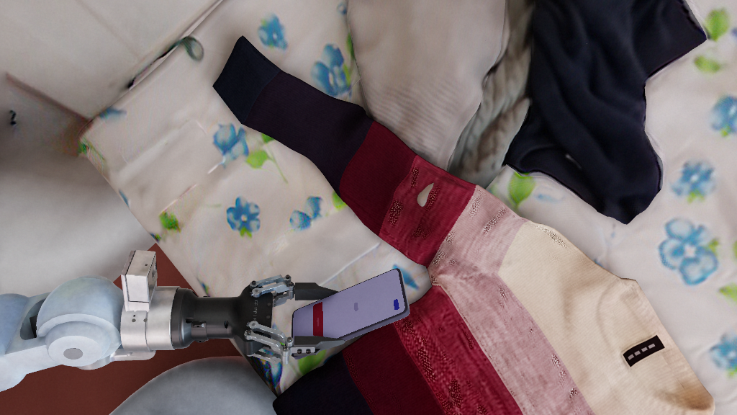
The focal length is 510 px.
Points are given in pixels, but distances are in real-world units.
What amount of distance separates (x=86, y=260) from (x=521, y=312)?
94.9cm

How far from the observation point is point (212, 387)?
96.2 cm

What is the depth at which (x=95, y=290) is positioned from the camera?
572mm

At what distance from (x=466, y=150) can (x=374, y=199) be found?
160 mm

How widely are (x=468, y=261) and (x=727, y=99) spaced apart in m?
0.472

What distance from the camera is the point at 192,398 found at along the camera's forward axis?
957mm

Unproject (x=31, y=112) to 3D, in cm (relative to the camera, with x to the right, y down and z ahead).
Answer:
(-49.8, -14.0, 75.0)

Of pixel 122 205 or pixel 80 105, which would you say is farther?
pixel 122 205

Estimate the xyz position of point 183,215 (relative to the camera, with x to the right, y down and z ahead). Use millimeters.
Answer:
(-293, 13, 807)

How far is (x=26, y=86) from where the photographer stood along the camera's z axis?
712mm

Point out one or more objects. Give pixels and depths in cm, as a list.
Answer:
- phone (356, 312): 61.9 cm
- dark navy sweater (608, 145): 74.2 cm

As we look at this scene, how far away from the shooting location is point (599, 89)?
73.2 centimetres

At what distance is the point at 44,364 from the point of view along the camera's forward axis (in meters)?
0.560

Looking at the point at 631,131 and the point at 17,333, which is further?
the point at 631,131

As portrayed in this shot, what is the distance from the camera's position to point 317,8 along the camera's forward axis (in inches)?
33.51

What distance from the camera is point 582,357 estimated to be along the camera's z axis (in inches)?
28.67

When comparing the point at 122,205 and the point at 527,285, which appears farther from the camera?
the point at 122,205

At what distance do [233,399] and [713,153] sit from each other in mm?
905
